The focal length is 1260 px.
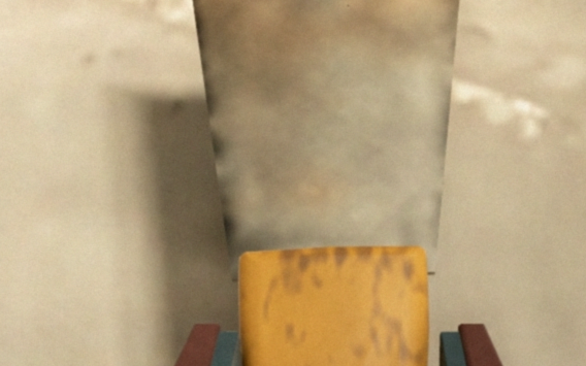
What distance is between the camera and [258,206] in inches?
8.80

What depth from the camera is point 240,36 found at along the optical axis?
24.5 cm

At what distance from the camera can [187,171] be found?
0.285 metres

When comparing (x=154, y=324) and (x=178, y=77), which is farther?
(x=178, y=77)

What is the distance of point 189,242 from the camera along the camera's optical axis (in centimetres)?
27.6

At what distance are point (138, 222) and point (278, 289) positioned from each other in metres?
0.079

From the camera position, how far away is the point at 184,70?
0.983ft

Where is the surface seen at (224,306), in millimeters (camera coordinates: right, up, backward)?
(-14, -26, -268)

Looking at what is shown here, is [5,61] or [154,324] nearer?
[154,324]

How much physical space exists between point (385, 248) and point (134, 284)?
0.078 m

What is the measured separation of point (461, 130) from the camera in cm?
28.8

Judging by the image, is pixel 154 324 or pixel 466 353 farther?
pixel 154 324

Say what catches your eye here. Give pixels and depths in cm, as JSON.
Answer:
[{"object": "metal scraper", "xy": [337, 147], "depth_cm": 22.9}]

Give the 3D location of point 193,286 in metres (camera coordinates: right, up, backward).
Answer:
(-0.021, -0.022, -0.271)

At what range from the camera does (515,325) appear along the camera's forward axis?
263 millimetres

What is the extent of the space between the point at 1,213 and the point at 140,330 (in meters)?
0.043

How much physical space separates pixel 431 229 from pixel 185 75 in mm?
100

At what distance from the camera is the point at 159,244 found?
27.6cm
